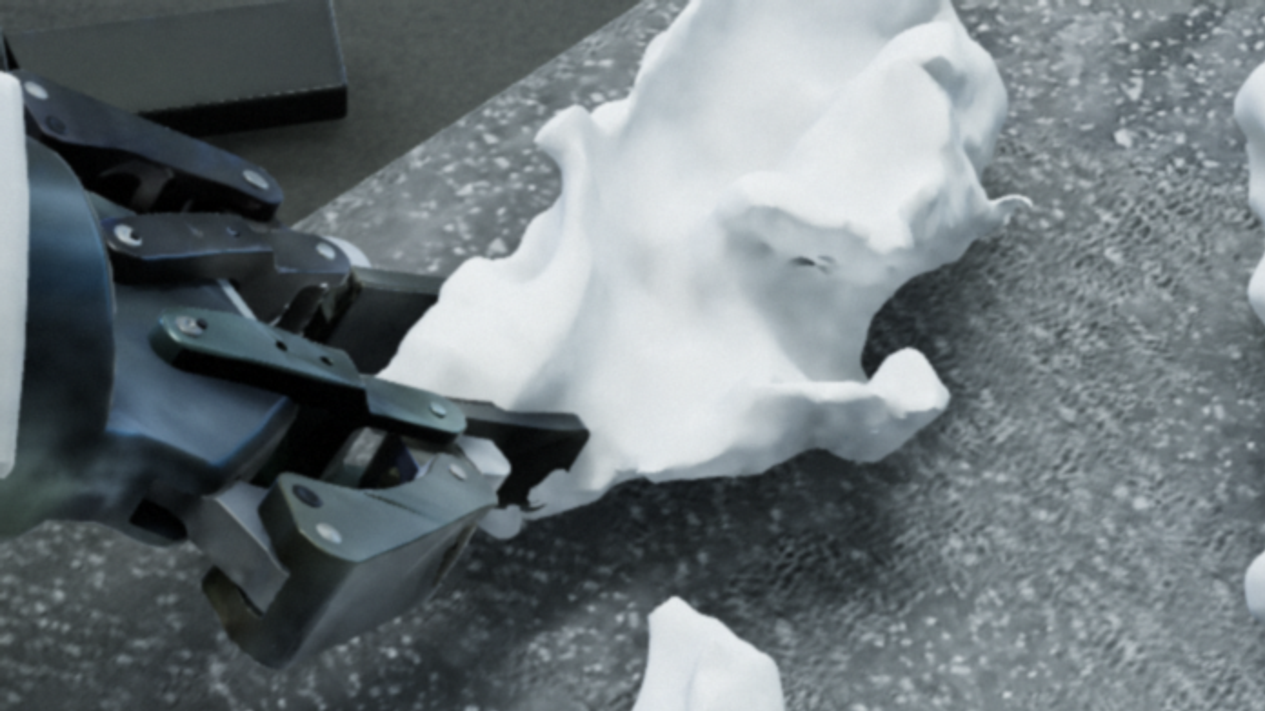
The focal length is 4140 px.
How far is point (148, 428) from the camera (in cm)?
71.2
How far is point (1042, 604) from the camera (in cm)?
83.2
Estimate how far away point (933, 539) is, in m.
0.84
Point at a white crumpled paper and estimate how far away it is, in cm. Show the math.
Position in the image: (655, 239)
Edge pixels: (438, 302), (983, 189)
Size in pixels = √((983 - 438)² + (302 - 189)²) = 557 px
True size ≈ 11.4 cm
Distance from the camera = focal length · true size / size in pixels = 4140 · 11.4 / 557 = 84.7 cm
